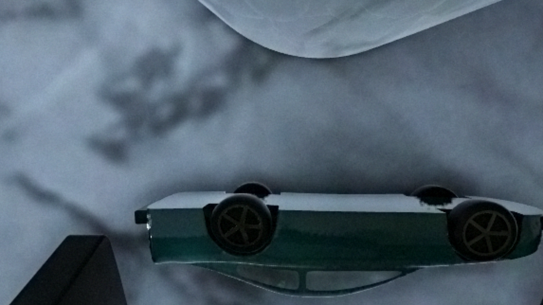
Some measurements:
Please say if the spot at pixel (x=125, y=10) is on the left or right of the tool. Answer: My answer: left.
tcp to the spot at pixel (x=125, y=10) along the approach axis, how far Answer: Around 20 millimeters to go.
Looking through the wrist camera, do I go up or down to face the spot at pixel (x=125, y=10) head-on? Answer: Nudge it up.
